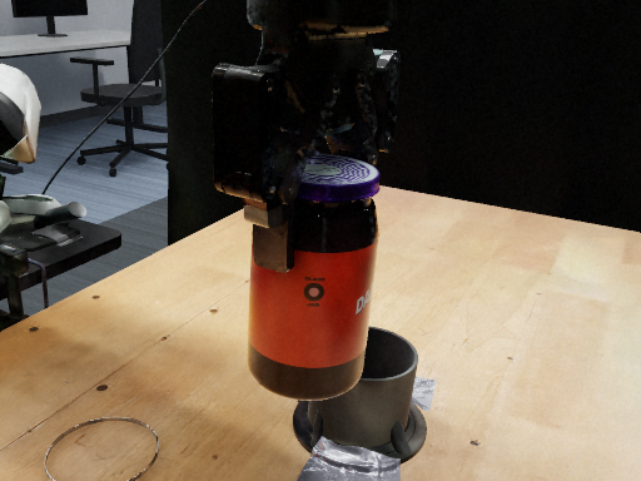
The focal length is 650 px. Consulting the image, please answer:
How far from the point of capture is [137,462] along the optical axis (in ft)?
1.536

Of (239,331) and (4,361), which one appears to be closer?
(4,361)

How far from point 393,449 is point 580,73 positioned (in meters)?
0.718

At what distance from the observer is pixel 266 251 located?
337 mm

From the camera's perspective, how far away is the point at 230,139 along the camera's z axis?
294 millimetres

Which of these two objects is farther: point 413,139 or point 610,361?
point 413,139

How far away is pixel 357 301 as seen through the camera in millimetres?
358

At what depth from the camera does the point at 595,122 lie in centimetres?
98.5

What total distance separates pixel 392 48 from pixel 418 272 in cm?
46.5

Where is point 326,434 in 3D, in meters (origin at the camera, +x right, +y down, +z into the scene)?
(0.004, 0.144, 0.485)

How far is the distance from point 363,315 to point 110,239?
2.001 feet

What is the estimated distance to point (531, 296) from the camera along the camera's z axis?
746mm

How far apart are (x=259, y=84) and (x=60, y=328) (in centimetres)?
45.3

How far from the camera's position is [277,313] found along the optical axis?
35.5 cm

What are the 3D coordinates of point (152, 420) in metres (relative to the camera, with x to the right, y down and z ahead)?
(-0.132, 0.141, 0.513)

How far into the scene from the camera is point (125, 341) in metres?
0.620

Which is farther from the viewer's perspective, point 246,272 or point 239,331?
point 246,272
